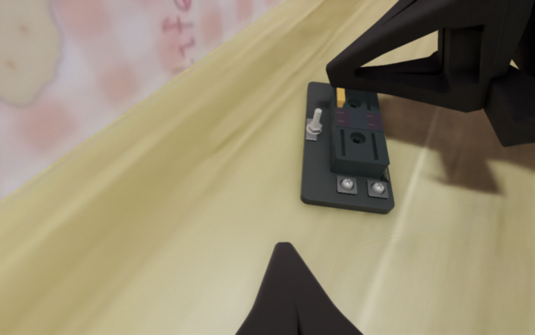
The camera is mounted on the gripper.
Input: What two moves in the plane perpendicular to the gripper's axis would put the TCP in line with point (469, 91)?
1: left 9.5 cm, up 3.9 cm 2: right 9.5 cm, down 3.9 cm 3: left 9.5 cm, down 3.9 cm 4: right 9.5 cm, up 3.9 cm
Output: 4
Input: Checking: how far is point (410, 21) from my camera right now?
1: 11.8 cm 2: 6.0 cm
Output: 1
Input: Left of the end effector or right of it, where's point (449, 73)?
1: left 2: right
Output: 2
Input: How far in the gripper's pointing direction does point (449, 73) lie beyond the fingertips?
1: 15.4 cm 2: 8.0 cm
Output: 2
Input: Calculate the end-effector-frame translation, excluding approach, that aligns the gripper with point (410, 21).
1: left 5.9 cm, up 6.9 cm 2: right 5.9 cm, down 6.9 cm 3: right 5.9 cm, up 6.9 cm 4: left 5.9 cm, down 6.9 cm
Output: 3
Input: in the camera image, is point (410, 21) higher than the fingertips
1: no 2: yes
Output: 2
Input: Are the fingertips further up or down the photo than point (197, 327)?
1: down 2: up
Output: 2
